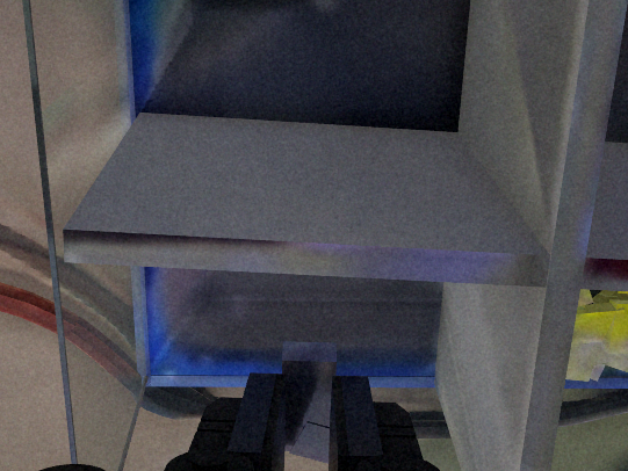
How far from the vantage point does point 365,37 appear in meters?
0.221

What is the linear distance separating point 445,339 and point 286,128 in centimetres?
8.0

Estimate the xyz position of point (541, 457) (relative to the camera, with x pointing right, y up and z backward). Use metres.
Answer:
(0.047, -0.046, -0.169)

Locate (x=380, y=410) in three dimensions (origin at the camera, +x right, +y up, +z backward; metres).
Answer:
(0.012, -0.031, -0.147)

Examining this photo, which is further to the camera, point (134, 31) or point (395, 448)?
point (134, 31)

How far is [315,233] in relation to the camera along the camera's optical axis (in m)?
0.154

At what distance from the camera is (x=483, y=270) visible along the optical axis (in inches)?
6.03

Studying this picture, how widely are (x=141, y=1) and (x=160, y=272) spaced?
0.257 feet

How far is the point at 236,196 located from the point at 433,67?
83mm

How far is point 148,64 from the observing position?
8.73 inches

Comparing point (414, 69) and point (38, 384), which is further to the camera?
point (38, 384)

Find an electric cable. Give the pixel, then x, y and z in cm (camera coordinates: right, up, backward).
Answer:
(41, 313), at (-8.1, -2.3, -24.3)

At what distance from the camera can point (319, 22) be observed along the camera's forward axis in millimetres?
219

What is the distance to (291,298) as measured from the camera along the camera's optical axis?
0.250 m

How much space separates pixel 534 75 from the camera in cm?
16.3

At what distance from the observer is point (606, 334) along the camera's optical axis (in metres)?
0.239

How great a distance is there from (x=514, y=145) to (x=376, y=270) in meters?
0.047

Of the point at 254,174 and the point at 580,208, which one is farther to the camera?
the point at 254,174
